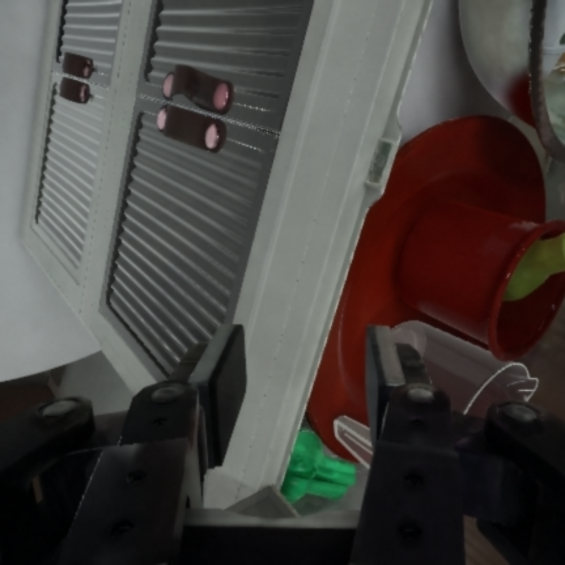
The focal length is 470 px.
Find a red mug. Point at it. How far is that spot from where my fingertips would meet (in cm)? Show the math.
Where the fingertips would meet: pixel (303, 358), depth ≈ 14.0 cm
Red mug: pixel (436, 253), depth ≈ 29.1 cm
Ahead = object depth − fingertip depth = 29.1 − 14.0 = 15.1 cm
Right of the fingertips ≈ 7.6 cm
Down from the fingertips ≈ -4.0 cm
Distance = √(ahead² + right² + down²) = √(15.1² + 7.6² + (-4.0)²) = 17.4 cm
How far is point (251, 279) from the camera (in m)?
0.270
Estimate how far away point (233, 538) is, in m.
0.061
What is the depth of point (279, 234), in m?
0.253
